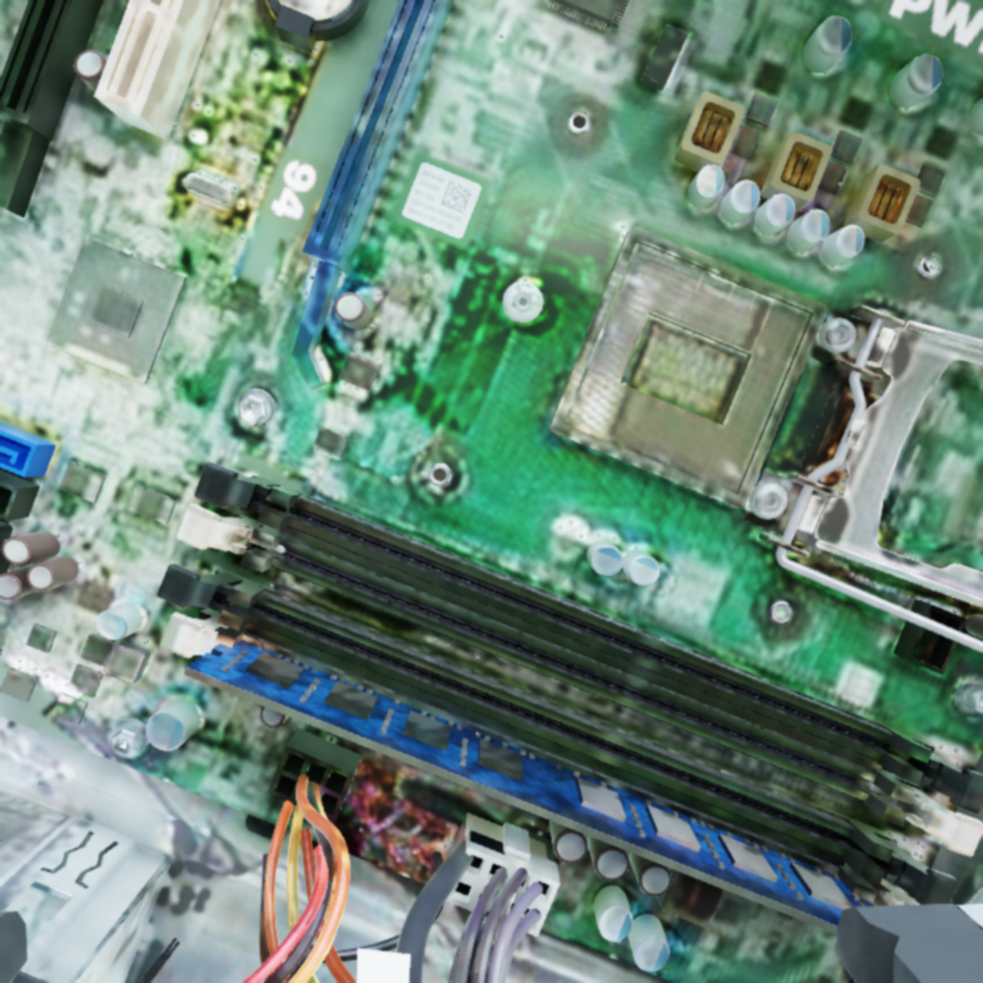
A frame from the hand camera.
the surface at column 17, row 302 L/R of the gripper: left
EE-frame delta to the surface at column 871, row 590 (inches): 3.4 to the right / 0.8 up / 3.8 forward
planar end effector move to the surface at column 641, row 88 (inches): 1.5 to the right / 4.8 up
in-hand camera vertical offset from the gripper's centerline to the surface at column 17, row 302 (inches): 3.1 up
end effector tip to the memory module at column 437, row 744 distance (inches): 3.0
